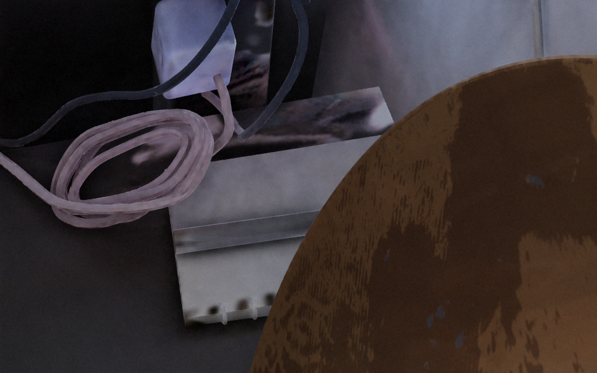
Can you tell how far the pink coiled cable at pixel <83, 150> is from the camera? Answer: 61.1 cm
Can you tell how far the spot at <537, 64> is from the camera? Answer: 37.0 cm
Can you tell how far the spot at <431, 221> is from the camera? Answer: 40.7 cm
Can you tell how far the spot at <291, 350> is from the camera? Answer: 47.7 cm
